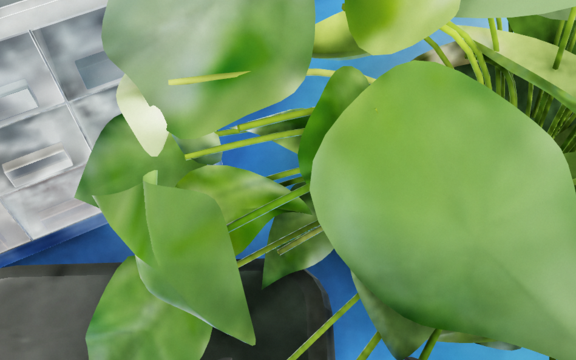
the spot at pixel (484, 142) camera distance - 153mm
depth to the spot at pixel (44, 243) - 438mm
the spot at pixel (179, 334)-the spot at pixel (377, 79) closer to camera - the spot at pixel (377, 79)
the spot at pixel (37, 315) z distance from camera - 340mm
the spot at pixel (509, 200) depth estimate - 152mm
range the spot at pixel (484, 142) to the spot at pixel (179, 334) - 167mm
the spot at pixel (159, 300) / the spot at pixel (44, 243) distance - 203mm
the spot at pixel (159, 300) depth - 271mm
